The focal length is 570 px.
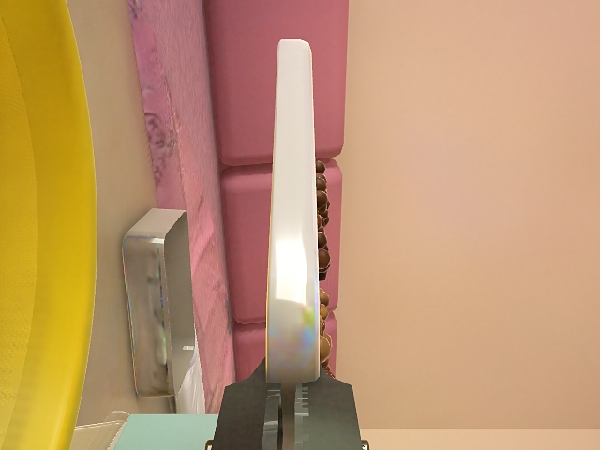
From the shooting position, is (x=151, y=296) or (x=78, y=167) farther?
(x=151, y=296)

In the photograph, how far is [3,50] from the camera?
226 millimetres

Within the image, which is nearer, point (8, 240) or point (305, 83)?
point (305, 83)

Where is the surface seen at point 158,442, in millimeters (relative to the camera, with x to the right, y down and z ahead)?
(-97, 150, 394)

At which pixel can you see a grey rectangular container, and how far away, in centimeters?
(146,286), 63.7 centimeters

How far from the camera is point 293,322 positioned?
0.126m

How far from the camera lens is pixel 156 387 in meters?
0.672

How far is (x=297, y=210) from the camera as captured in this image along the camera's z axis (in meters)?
0.146

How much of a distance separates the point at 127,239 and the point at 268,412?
54.5 cm

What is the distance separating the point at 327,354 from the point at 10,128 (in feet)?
0.537

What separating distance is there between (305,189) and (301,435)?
2.59 inches

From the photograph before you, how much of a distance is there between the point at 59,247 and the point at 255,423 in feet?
0.570

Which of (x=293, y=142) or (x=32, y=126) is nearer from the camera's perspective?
(x=293, y=142)

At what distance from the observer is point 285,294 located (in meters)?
0.129

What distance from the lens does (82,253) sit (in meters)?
0.256

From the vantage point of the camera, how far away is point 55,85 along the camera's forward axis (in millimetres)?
240

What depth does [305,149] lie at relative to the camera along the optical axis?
0.534 ft

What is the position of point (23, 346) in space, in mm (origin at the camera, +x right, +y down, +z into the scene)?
(-115, 51, 239)
